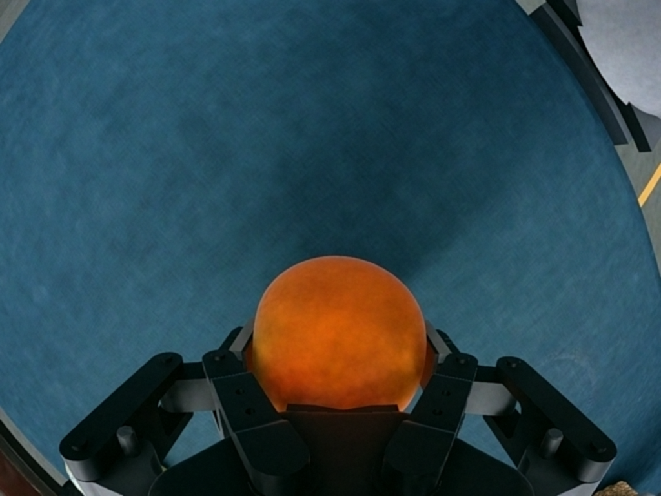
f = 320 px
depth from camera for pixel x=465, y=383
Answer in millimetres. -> I'd say 79 mm.
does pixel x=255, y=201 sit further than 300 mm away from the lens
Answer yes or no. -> no
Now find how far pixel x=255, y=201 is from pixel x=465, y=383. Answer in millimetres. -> Roughly 153 mm.
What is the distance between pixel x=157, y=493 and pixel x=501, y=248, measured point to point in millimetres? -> approx 219 mm
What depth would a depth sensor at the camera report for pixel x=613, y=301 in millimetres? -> It's about 206 mm away.
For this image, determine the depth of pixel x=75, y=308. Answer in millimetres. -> 202 mm.
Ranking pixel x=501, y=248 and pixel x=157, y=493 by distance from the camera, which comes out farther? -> Pixel x=501, y=248.
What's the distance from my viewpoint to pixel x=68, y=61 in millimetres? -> 167 mm, roughly.
